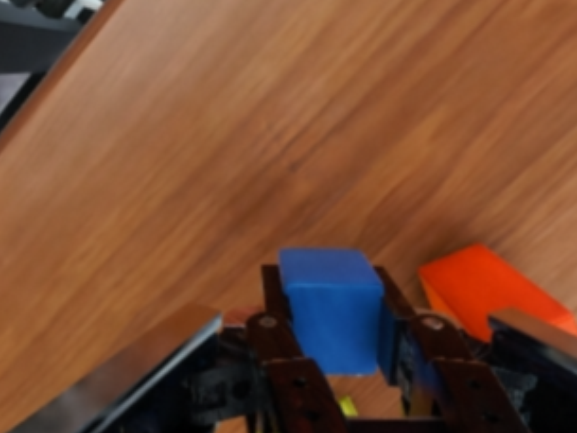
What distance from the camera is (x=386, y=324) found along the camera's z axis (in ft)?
0.46

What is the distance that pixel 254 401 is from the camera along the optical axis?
0.12m

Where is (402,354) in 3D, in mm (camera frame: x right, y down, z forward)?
(29, 35, 132)

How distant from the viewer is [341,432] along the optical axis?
3.21 inches

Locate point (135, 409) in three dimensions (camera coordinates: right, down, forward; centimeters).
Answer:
(-2.9, 3.5, 8.9)

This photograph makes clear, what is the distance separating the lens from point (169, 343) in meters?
0.10

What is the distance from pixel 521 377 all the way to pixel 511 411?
1.26 inches

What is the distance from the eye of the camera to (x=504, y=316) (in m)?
0.12

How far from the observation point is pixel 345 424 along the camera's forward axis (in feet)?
0.27

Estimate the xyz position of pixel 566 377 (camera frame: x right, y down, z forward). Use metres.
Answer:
(0.057, 0.033, 0.110)

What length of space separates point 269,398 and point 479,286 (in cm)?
12.3

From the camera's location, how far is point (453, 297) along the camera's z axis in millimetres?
189

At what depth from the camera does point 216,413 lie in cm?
11.6

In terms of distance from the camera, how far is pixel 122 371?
9.1 centimetres
